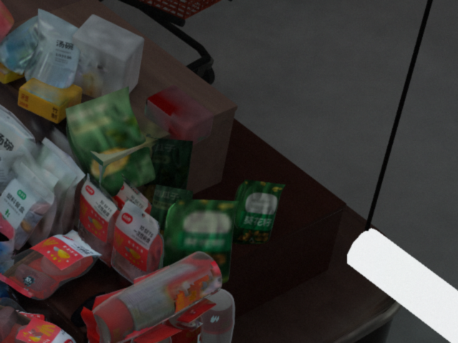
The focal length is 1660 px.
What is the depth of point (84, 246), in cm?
462.4
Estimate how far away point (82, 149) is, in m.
4.597
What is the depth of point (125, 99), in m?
4.655
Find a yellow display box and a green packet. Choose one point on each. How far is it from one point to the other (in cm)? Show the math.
Yellow display box: at (39, 94), depth: about 464.5 cm
Green packet: at (101, 126), depth: about 460.6 cm
Offset across the image: about 19.8 cm
Depth offset = 464.5 - 460.6 = 3.9 cm
Distance = sqrt(offset across the image^2 + depth offset^2) = sqrt(19.8^2 + 3.9^2) = 20.2 cm
